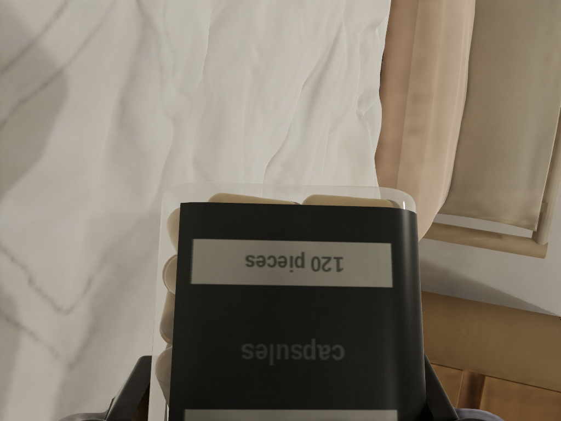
In camera coordinates, the surface at (x=511, y=287) has a depth of 1693 mm.
Of the surface at (x=267, y=280) and the surface at (x=495, y=293), the camera is farther from the surface at (x=495, y=293).
The distance from the camera to the surface at (x=422, y=229) is 1195 mm.
